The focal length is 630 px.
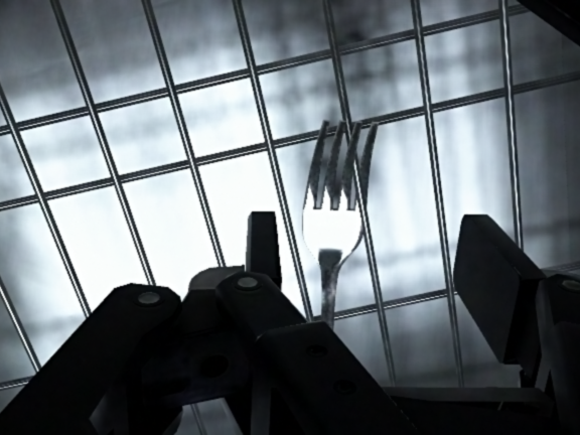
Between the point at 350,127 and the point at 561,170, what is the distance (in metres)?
0.095

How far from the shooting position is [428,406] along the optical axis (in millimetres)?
95

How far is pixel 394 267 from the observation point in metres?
0.264

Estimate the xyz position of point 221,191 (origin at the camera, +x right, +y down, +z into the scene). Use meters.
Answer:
(-0.027, -0.010, 0.248)

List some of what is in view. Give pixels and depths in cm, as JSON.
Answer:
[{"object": "fork", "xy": [342, 230], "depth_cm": 22.7}]

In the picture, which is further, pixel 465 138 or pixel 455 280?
pixel 465 138

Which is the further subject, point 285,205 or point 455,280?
point 285,205

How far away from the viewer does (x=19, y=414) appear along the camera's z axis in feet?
0.275

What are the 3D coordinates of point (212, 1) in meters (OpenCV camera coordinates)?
(-0.027, -0.076, 0.219)

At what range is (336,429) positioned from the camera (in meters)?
0.078

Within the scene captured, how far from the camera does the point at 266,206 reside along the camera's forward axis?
252 mm

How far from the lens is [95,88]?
9.04 inches

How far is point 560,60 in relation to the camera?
0.235m

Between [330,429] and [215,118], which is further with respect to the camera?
[215,118]

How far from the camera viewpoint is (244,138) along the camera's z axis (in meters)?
0.241

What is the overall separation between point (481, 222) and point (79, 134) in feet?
0.503

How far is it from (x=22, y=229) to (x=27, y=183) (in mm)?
20

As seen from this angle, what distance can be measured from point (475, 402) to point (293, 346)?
0.032 m
